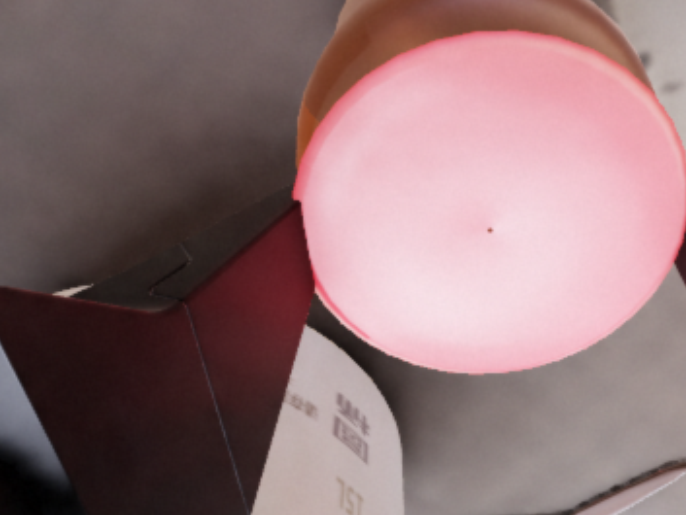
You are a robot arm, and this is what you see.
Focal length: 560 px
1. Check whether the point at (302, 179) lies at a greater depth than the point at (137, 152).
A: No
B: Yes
A
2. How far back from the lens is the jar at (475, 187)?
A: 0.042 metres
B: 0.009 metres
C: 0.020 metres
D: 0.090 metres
D
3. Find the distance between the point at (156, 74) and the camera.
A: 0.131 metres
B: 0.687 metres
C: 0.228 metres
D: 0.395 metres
C
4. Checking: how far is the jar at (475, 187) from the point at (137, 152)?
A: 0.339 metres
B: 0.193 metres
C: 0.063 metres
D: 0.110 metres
B
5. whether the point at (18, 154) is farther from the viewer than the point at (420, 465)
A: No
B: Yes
A
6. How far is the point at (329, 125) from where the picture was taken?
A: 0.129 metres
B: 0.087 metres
B
